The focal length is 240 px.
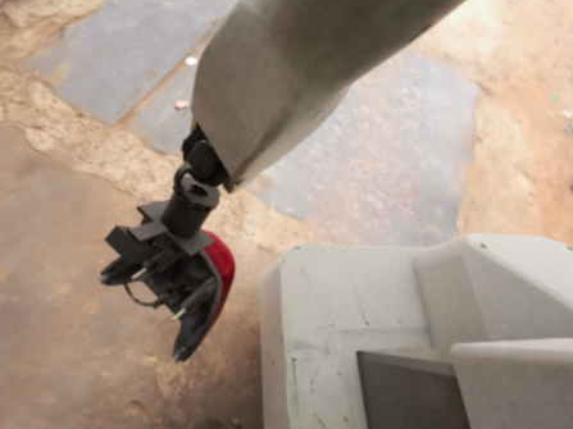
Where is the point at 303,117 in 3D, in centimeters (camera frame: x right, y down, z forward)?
(0.8, -6.9, 19.4)

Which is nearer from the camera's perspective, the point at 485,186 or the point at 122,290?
the point at 122,290

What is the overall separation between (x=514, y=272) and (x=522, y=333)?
0.08 metres

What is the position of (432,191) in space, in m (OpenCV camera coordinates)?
(0.536, -0.066, 1.028)

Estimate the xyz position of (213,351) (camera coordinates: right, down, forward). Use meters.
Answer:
(-0.186, 0.345, 0.537)

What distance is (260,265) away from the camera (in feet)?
2.22

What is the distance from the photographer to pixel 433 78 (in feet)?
4.55

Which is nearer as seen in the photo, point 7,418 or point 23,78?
point 7,418

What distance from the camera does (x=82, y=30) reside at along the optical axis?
0.86m

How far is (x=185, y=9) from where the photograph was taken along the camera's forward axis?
1.07 metres

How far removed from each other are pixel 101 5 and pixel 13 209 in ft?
2.84

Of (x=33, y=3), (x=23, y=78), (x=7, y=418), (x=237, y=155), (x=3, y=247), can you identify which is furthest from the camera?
(x=33, y=3)

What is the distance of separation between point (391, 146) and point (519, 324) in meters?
0.83

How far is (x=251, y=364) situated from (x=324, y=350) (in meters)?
0.27

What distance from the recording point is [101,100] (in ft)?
2.48

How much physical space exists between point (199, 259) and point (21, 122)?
750mm

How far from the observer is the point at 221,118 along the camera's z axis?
21.4 centimetres

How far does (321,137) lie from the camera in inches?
38.61

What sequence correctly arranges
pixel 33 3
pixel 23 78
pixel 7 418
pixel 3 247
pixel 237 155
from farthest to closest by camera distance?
pixel 33 3 → pixel 23 78 → pixel 3 247 → pixel 7 418 → pixel 237 155

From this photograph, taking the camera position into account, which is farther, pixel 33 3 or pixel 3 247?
pixel 33 3

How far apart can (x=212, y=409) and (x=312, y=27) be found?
671mm

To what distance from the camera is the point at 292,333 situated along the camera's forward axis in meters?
0.38

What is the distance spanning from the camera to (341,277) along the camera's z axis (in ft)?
1.48
